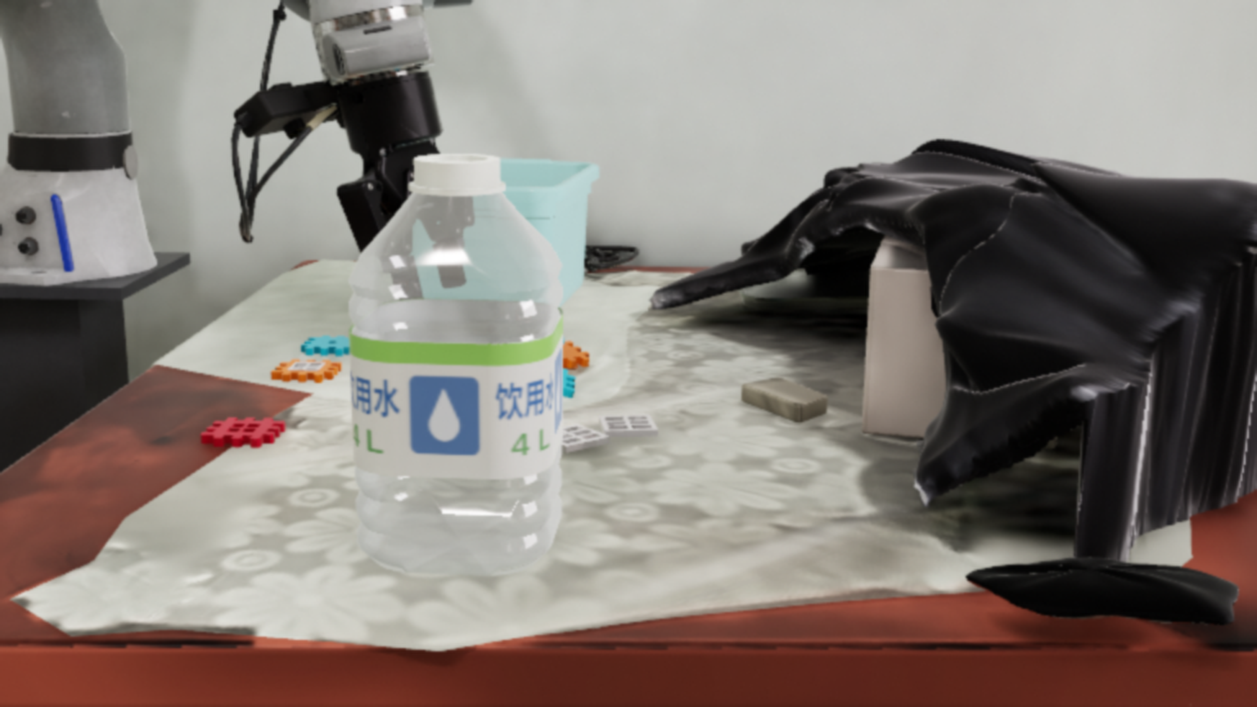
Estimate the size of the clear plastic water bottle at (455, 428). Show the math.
Actual size ~ 19.3 cm
Endpoints: (455, 196), (455, 574)
Size in the image = 574 - 196 = 378 px
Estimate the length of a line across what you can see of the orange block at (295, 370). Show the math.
Actual size ~ 5.2 cm
Endpoints: (271, 370), (340, 370)
Size in the image = 340 - 271 = 69 px
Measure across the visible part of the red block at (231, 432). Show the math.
Actual size ~ 5.1 cm
Endpoints: (201, 432), (279, 432)
Size in the image = 279 - 201 = 78 px
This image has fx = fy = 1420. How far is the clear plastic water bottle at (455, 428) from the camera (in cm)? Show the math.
Distance from the camera = focal length * actual size / size in the image = 1420 * 19.3 / 378 = 72.5 cm
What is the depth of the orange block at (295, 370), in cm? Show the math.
Distance from the camera = focal length * actual size / size in the image = 1420 * 5.2 / 69 = 107.0 cm
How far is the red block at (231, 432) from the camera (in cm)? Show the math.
Distance from the camera = focal length * actual size / size in the image = 1420 * 5.1 / 78 = 92.8 cm
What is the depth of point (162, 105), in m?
1.594
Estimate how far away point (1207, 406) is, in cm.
81.8
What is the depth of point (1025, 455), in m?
0.743
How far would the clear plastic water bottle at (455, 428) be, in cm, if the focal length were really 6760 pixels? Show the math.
Distance from the camera = focal length * actual size / size in the image = 6760 * 19.3 / 378 = 345.2 cm
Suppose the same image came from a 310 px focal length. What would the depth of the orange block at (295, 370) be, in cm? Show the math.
Distance from the camera = focal length * actual size / size in the image = 310 * 5.2 / 69 = 23.4 cm
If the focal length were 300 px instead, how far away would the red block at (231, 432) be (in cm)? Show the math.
Distance from the camera = focal length * actual size / size in the image = 300 * 5.1 / 78 = 19.6 cm
